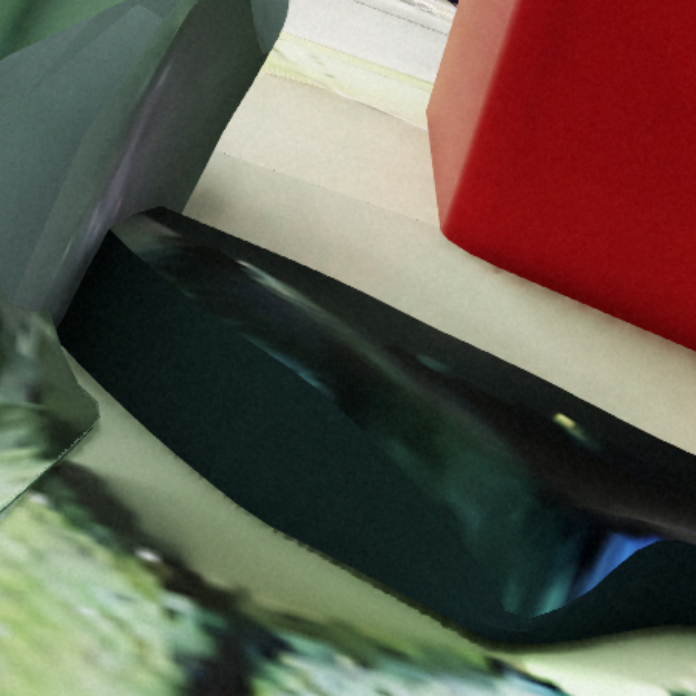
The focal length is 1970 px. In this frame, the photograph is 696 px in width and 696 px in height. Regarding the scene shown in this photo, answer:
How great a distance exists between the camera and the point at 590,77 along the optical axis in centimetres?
61.9

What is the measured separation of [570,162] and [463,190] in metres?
0.04

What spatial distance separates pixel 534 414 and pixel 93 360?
119mm

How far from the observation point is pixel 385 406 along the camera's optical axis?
37.6cm

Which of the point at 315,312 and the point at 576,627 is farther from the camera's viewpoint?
the point at 315,312

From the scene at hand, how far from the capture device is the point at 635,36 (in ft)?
2.00

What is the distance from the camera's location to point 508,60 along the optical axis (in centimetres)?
63.3

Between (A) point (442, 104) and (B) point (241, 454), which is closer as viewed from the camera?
(B) point (241, 454)

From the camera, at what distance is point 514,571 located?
0.35 metres

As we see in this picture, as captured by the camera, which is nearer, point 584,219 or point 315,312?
point 315,312

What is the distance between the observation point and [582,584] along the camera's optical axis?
0.35 metres

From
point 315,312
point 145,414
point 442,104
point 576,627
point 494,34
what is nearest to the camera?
point 576,627

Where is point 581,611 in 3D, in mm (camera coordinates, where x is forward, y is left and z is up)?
(351, -42, -47)

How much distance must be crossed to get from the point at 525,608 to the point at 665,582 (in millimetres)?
39

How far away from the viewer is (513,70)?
632 millimetres

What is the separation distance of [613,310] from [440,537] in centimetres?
30.5

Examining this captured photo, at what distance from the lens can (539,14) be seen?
621mm

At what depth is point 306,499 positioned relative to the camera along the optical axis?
0.35 m

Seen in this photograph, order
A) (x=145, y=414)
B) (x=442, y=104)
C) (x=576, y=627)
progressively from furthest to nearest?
(x=442, y=104) > (x=145, y=414) > (x=576, y=627)

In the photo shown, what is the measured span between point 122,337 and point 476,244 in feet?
0.89

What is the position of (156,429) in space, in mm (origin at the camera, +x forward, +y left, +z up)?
(377, 36, -16)

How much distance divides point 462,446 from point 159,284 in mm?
70

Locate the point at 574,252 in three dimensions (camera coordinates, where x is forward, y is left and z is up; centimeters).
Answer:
(63.9, -7.4, 3.1)
